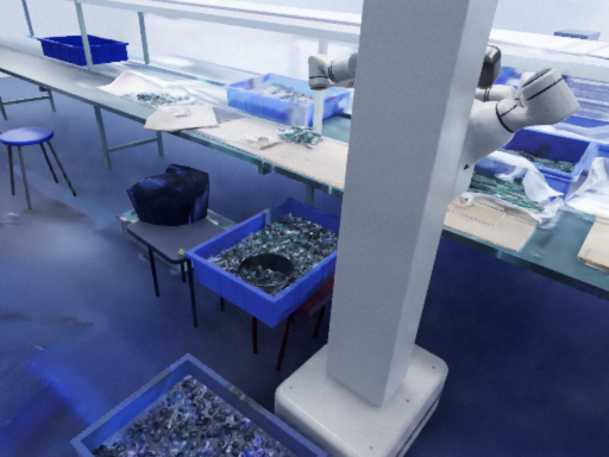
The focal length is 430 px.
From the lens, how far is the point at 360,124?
3.251ft

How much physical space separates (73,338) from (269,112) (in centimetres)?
145.1

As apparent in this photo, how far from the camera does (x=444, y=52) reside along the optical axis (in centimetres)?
81.2

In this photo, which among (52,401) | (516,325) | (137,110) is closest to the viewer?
(52,401)

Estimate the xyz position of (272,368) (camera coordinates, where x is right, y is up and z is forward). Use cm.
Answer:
(-13.4, -59.6, 182.4)

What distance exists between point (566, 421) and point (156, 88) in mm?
2745

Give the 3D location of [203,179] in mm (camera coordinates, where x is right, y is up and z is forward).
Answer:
(-456, 224, 1941)

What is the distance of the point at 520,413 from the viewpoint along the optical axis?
169.1cm

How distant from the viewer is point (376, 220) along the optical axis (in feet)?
3.49

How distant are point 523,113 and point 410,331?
0.66 m

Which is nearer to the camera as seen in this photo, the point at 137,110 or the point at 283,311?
the point at 283,311

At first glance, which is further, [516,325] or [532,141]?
[516,325]

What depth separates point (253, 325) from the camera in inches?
71.04

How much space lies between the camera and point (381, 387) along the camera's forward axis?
1281 millimetres

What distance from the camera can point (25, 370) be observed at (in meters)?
1.75

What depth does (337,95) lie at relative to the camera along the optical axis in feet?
7.48

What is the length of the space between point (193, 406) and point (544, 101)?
1.32 m

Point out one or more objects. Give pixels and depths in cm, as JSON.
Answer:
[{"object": "white plastic bag", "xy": [527, 170], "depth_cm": 151.9}, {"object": "tan cardboard sheet", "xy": [289, 155], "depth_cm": 182.0}]
